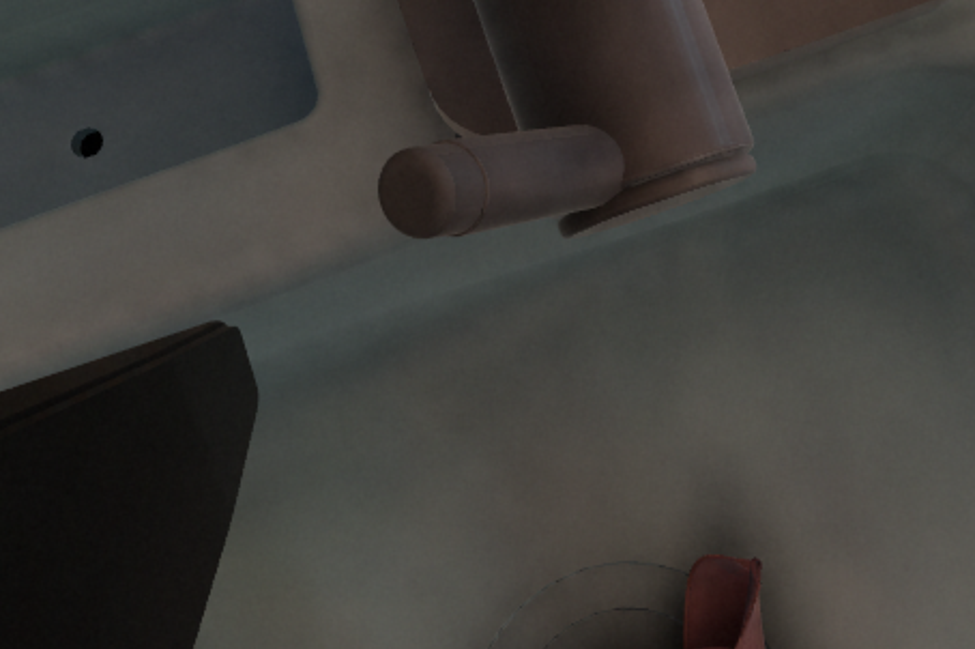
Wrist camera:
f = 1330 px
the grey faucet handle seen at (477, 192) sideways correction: left 15 millimetres
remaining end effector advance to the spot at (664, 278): 88 millimetres
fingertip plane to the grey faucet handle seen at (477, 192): 9 millimetres
